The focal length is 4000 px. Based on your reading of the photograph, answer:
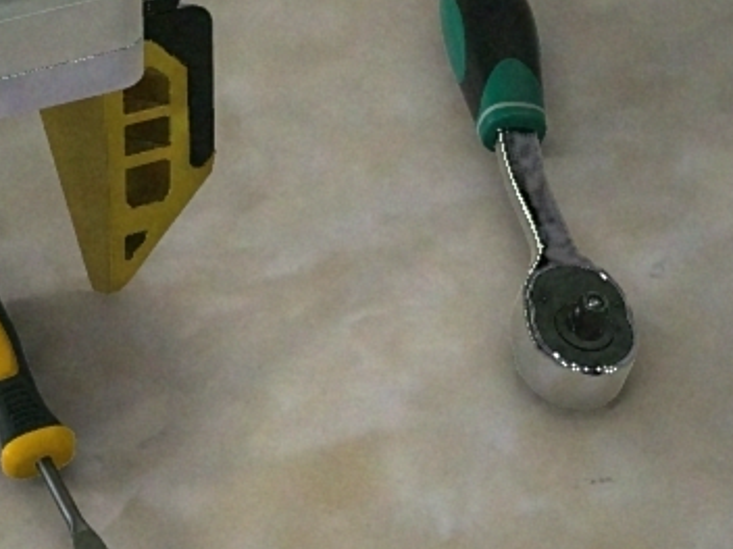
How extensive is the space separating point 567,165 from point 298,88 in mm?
70

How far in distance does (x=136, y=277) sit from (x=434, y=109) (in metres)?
0.10

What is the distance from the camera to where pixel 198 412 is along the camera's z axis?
91.8 centimetres

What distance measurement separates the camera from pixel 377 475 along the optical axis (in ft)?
2.98

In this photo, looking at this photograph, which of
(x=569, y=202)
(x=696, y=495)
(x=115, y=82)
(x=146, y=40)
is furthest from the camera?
(x=569, y=202)

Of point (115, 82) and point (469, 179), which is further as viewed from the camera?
point (469, 179)

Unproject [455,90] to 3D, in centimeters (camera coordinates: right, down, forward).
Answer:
(2.2, -4.6, 100.6)

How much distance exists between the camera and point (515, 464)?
0.92m

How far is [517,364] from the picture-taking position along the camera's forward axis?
93.1cm

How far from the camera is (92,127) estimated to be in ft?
2.86

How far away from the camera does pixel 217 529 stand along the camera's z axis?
2.929ft

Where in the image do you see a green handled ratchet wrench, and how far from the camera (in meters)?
(592, 323), 0.922 meters

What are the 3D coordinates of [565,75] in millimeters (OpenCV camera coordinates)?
(50, -50, 1014)

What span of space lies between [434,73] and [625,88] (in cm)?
4.9

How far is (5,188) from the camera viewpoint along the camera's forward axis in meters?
0.96

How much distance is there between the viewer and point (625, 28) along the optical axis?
1.03 m

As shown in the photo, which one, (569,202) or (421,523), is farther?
(569,202)
